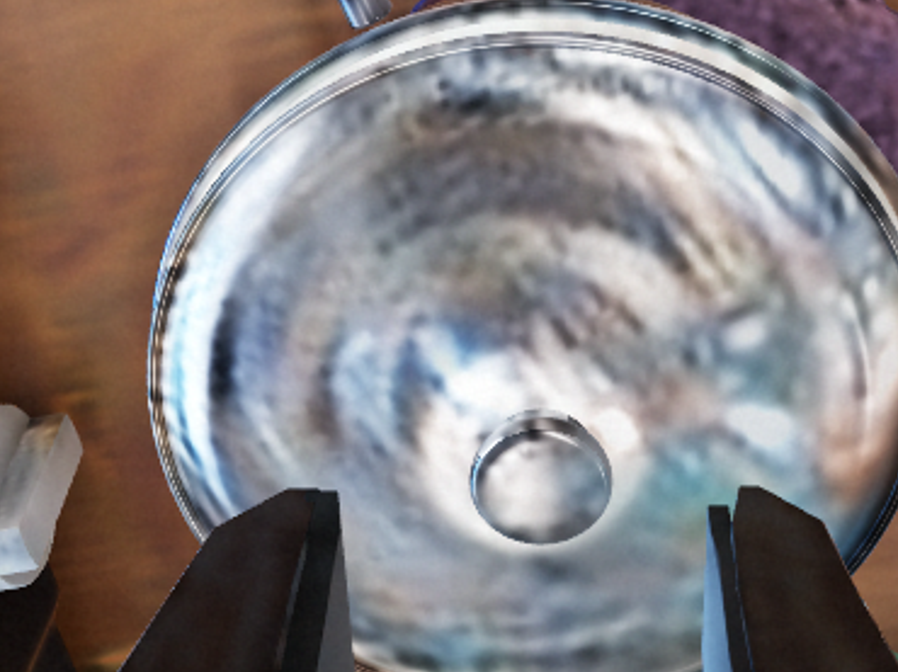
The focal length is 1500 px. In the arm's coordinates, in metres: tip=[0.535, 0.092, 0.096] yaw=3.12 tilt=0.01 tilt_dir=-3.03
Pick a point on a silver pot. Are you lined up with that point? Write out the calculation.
Silver pot: pixel (428, 25)
Spot straight below the gripper: (529, 479)
Offset right in the picture ≈ -0.012 m
Offset up in the picture ≈ 0.048 m
Picture right, in the arm's axes = (cos(yaw), sin(yaw)) = (cos(3.12), sin(3.12)) = (-1.000, 0.022)
Picture up, in the arm's axes = (-sin(yaw), cos(yaw)) = (-0.022, -1.000)
Move = offset right × picture right + offset up × picture up = -0.012 × (-1.000, 0.022) + 0.048 × (-0.022, -1.000) = (0.011, -0.048) m
Goal = tip + move = (0.535, 0.092) + (0.011, -0.048) = (0.546, 0.044) m
Length of the move = √(0.011² + (-0.048)²) = 0.049 m
Lined up (within 0.02 m)? 0.049 ≥ 0.02, so no
